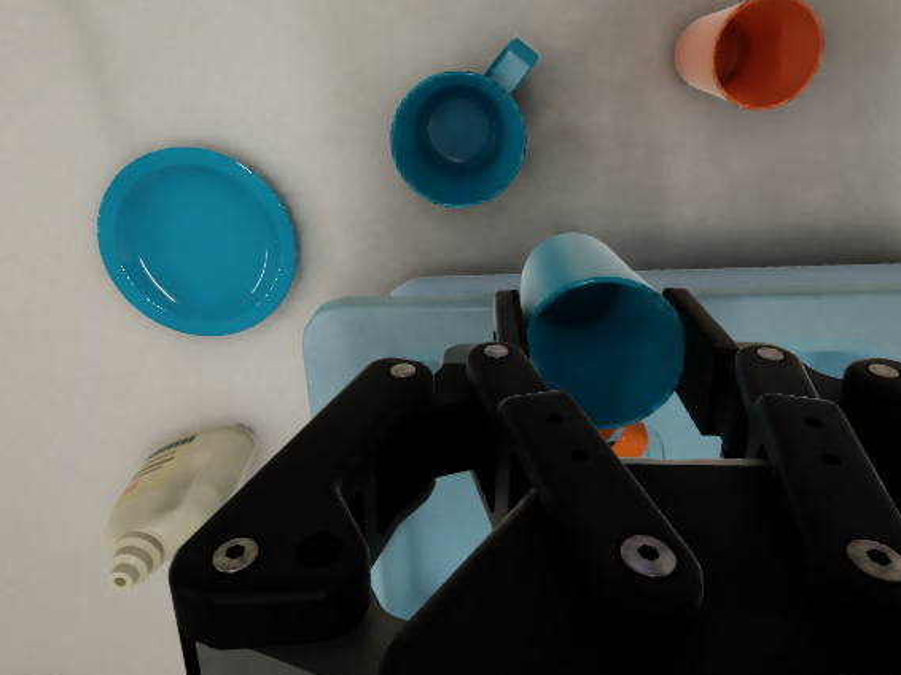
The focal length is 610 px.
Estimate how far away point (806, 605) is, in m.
0.069
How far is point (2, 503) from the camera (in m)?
0.365
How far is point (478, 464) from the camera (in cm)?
12.1
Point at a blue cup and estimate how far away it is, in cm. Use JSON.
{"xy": [479, 155], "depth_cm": 29.2}
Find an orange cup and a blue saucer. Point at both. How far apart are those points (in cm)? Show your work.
Orange cup: pixel (776, 37), depth: about 25.1 cm
Blue saucer: pixel (188, 253), depth: about 30.9 cm
Gap across the image: about 28.0 cm
Depth gap = 30.9 - 25.1 = 5.8 cm
Distance = sqrt(gap across the image^2 + depth gap^2) = sqrt(28.0^2 + 5.8^2) = 28.6 cm
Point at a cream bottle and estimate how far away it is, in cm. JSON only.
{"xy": [174, 503], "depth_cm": 29.1}
